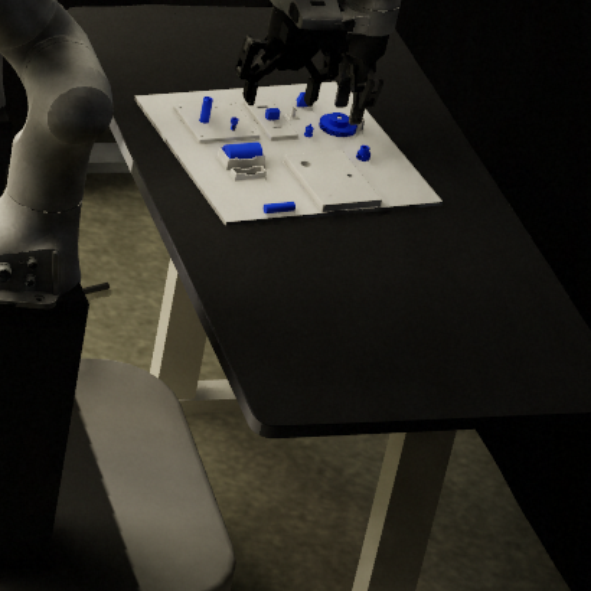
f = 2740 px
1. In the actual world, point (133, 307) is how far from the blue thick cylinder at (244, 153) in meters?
1.15
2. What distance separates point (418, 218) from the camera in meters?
4.34
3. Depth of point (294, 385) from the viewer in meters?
3.90
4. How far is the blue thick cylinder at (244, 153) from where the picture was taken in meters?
4.35
